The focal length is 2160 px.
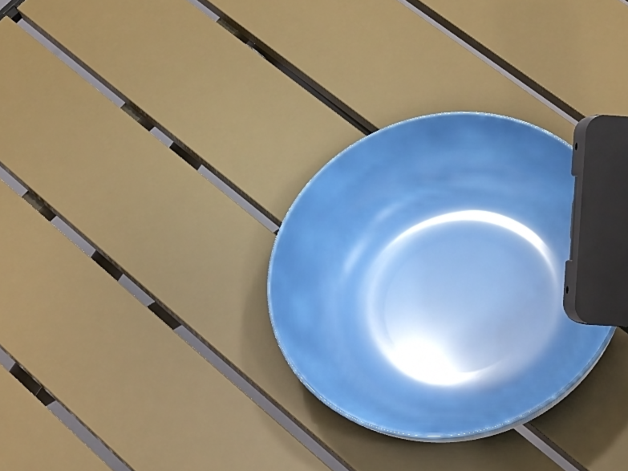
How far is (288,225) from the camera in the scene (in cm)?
81.2

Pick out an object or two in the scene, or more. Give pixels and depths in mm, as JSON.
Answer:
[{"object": "blue dish", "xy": [469, 252], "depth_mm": 822}]

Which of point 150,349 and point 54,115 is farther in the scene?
point 54,115

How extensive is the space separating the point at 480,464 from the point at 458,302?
6.6cm

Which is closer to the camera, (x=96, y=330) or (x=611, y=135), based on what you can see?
(x=611, y=135)

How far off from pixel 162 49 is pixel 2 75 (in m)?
0.07

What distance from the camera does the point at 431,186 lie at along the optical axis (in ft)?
2.74

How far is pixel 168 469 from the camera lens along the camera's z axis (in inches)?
31.77

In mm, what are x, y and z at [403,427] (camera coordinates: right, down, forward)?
(33, 69, 782)

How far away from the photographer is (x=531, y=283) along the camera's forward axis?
810 mm

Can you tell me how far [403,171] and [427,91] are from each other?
0.153ft

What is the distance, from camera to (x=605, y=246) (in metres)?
0.67

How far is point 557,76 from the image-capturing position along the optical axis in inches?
33.63

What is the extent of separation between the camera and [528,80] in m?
0.86

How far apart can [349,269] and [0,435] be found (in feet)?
0.49

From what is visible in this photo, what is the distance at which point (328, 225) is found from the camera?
827 millimetres

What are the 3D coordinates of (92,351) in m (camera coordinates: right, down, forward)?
(-0.086, 0.045, 0.839)

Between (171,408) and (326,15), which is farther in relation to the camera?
(326,15)
